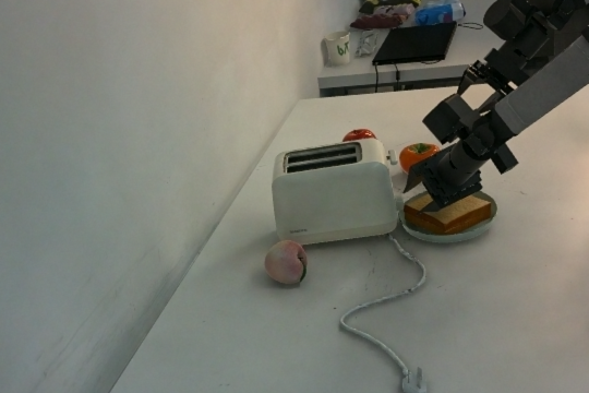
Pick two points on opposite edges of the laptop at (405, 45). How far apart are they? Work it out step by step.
Physical size ≈ 22.5 cm
Edge pixels: (379, 48), (451, 40)
Size in pixels = √((451 - 379)² + (48 - 40)²) = 72 px
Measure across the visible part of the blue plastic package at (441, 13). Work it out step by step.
Physical size ≈ 16.6 cm
Edge pixels: (414, 18), (464, 10)
Size in pixels = √((464 - 414)² + (18 - 10)²) = 51 px
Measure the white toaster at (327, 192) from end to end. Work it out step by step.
Physical size ≈ 21.9 cm
Edge pixels: (272, 199), (392, 185)
Size in pixels = √((392 - 272)² + (199 - 185)²) = 121 px
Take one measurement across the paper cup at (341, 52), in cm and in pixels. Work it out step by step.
Physical size ≈ 11.7 cm
Edge pixels: (335, 31), (345, 64)
Size in pixels = √((345 - 335)² + (64 - 31)²) = 34 px
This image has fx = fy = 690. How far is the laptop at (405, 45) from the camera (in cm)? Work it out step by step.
Distance = focal length · physical size / size in pixels = 690 · 22.5 / 72 = 215.6 cm
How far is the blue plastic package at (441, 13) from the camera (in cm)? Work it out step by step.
Distance = focal length · physical size / size in pixels = 690 · 16.6 / 51 = 224.6 cm
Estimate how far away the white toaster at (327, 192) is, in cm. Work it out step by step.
Distance = focal length · physical size / size in pixels = 690 · 21.9 / 121 = 124.9 cm
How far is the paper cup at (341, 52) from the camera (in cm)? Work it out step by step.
Distance = focal length · physical size / size in pixels = 690 · 11.7 / 34 = 237.4 cm
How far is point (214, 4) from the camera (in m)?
1.500
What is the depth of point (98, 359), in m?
1.115
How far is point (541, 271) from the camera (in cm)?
114.7
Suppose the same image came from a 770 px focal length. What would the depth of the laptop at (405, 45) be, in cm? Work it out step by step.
Distance = focal length · physical size / size in pixels = 770 · 22.5 / 72 = 240.6 cm
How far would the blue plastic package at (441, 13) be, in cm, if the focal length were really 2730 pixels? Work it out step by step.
Distance = focal length · physical size / size in pixels = 2730 · 16.6 / 51 = 888.6 cm
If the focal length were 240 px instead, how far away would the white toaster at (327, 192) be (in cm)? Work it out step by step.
Distance = focal length · physical size / size in pixels = 240 · 21.9 / 121 = 43.4 cm
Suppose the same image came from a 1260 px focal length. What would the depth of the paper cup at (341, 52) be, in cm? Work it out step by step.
Distance = focal length · physical size / size in pixels = 1260 · 11.7 / 34 = 433.6 cm
